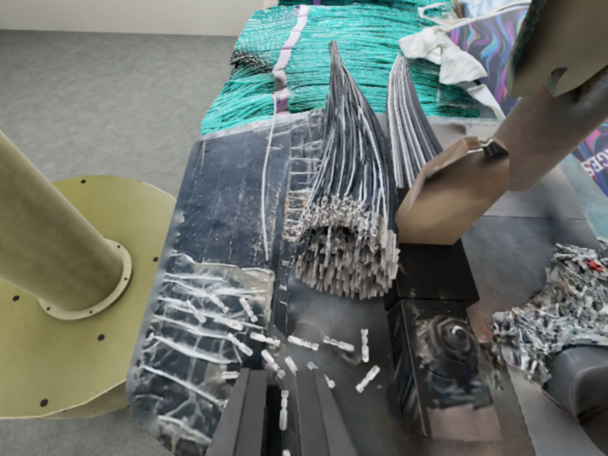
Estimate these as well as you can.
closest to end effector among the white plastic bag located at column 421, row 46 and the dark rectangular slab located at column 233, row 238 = The dark rectangular slab
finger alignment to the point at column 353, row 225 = 3 centimeters right, 8 centimeters up
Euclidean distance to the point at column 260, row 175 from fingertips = 15 centimeters
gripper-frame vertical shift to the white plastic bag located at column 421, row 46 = 26 centimeters up
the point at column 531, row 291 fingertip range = 16 centimeters
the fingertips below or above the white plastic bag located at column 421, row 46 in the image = Below
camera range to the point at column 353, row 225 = 14 centimeters
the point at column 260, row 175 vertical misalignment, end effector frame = 11 centimeters up
